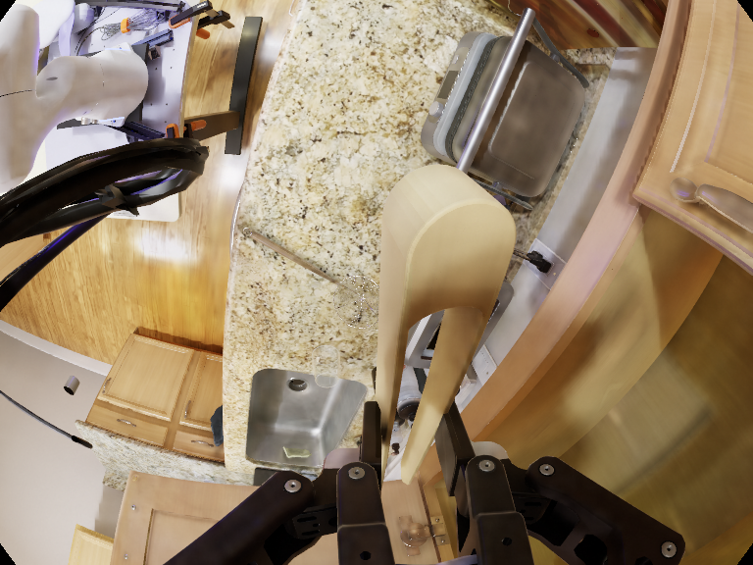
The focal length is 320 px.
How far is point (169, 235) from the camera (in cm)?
149.5
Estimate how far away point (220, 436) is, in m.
1.34
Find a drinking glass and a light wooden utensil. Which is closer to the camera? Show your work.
Drinking glass: pixel (322, 362), depth ≈ 82.8 cm
Light wooden utensil: pixel (446, 231), depth ≈ 5.5 cm
Compare the depths: 5.5 < 82.8
Closer to the camera: light wooden utensil
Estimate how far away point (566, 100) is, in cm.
45.3
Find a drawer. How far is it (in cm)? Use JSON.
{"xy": [142, 428], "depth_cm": 121.4}
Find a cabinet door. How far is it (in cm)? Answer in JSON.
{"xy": [159, 383], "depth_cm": 149.6}
